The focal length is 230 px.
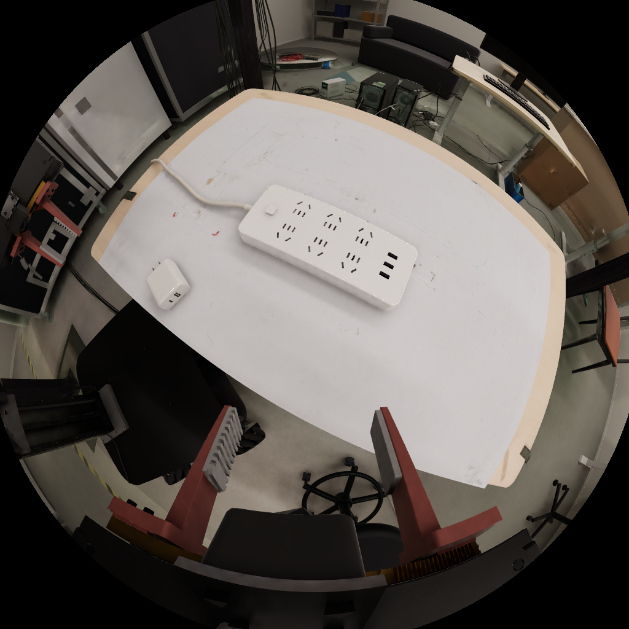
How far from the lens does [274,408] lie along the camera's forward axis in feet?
2.780

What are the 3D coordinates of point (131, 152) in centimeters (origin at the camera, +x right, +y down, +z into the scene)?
(-126.8, -111.9, 91.2)

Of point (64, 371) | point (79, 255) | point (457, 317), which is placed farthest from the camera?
point (79, 255)

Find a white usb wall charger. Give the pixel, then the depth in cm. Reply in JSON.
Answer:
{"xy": [162, 277], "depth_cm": 24.3}

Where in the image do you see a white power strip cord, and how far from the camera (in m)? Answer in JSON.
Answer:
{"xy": [233, 204], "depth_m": 0.276}

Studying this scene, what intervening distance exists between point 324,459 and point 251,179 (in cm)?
96.9

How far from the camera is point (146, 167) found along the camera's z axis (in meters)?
1.081

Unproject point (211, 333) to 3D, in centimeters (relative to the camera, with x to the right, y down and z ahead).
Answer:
(-12.7, 2.3, 26.1)

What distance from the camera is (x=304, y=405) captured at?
0.248 metres

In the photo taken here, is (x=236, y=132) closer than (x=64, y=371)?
Yes

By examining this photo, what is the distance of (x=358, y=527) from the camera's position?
393 millimetres

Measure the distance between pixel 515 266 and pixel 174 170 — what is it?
25.79 inches

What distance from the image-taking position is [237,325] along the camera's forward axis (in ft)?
0.862

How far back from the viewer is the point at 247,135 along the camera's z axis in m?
0.325

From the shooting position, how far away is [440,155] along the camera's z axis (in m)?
0.353

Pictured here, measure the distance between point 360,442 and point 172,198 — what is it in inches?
18.25

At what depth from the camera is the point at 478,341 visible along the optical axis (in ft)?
0.868

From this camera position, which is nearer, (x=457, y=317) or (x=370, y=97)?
(x=457, y=317)

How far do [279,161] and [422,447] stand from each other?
474 mm
